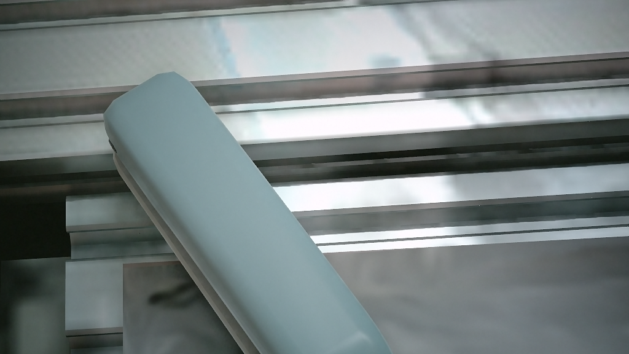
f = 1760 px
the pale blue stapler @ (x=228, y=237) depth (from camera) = 41 cm
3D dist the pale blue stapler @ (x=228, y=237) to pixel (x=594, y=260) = 10 cm
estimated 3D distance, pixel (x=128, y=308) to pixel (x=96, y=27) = 8 cm
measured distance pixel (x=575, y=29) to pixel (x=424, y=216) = 7 cm
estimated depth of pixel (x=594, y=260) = 45 cm
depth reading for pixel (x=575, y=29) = 48 cm
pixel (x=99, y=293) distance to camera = 47 cm
